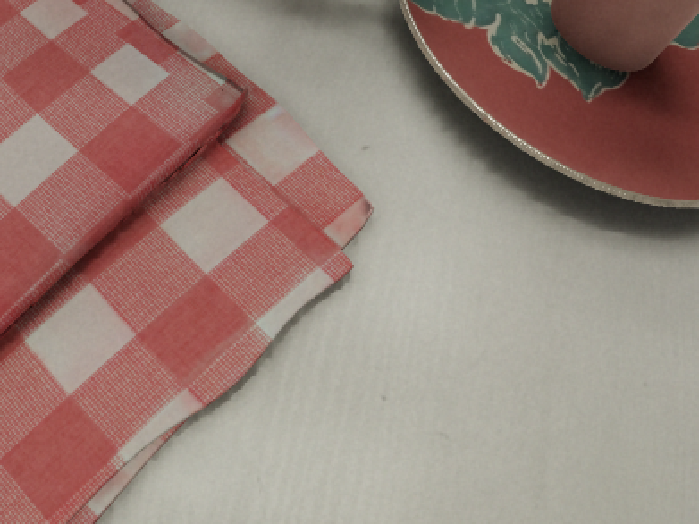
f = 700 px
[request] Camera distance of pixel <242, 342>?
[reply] About 23.6 cm.
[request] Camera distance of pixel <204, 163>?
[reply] About 26.5 cm.
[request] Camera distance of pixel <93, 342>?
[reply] About 22.8 cm.
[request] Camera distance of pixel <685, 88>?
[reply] About 32.4 cm.
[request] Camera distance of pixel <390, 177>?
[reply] About 28.0 cm.
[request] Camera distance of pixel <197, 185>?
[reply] About 26.0 cm.
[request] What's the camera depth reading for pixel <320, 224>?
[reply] About 26.2 cm.
